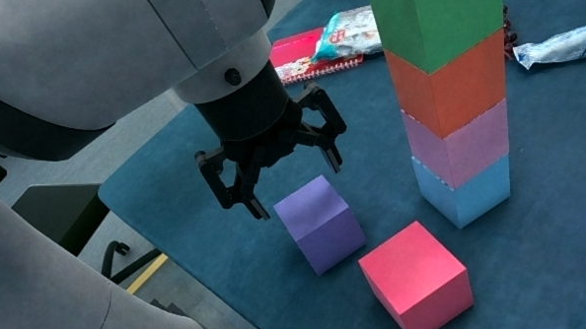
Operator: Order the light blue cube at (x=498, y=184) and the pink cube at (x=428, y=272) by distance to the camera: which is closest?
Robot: the pink cube
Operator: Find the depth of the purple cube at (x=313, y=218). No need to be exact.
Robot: around 45 centimeters
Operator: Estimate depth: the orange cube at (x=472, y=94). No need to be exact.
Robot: around 35 centimeters
